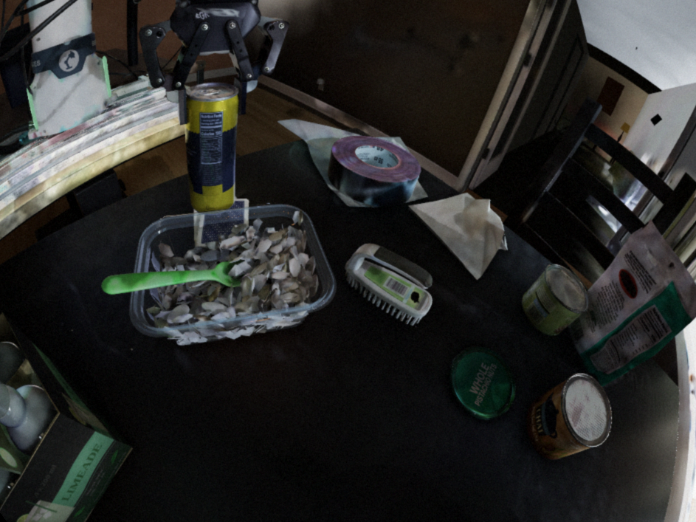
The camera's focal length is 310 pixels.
1. Please report the distance between the lens and the white napkin at x=452, y=215.
About 19.1 inches.
2. In three-dimensional space, how far apart are the surface at x=296, y=248 and the white napkin at x=452, y=215?
About 11.5 inches.
3. Between the chair at x=584, y=235 and the green plastic utensil at x=133, y=283, how far is it?
About 38.6 inches.
4. Depth to the chair at x=584, y=235, please.
About 27.1 inches.
5. Could you estimate how far the surface at x=480, y=83 is from the camera?
About 62.6 inches.
6. How far from the camera would you say the surface at x=494, y=1 is?
About 48.1 inches.
